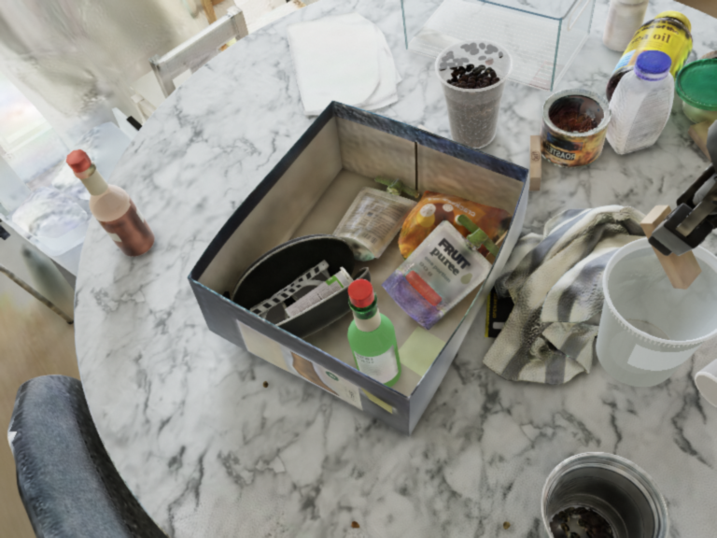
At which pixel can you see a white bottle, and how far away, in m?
(646,112), 0.816 m

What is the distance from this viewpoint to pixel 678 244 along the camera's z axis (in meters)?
0.482

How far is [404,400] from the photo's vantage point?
611 mm

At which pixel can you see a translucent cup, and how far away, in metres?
[481,114], 0.854 metres

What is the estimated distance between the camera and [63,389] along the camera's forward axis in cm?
80.8

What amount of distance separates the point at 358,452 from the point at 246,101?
593mm

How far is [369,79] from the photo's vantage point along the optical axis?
1.014 m

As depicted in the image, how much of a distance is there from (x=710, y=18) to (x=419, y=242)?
629mm

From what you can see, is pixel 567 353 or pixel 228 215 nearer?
pixel 567 353

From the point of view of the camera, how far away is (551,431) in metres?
0.689

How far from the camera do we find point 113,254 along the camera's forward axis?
89.8 centimetres

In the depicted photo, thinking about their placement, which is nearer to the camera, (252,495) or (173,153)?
(252,495)

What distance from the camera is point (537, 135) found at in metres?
0.882

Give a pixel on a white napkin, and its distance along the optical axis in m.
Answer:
(317,47), 1.077 m

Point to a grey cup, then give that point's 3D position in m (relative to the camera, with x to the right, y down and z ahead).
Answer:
(591,485), at (0.212, 0.197, 0.599)

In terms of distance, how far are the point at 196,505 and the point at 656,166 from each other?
0.700m

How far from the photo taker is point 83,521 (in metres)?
0.669

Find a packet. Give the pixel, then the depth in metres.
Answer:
[426,282], 0.747 metres

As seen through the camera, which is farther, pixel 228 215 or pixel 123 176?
pixel 123 176

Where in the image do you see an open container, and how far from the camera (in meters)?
(580, 154), 0.854 meters

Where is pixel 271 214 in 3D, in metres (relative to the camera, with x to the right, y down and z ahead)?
(-0.106, -0.067, 0.803)

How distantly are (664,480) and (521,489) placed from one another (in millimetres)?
139

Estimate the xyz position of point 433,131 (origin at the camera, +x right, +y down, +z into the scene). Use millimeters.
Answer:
(108, -198, 947)
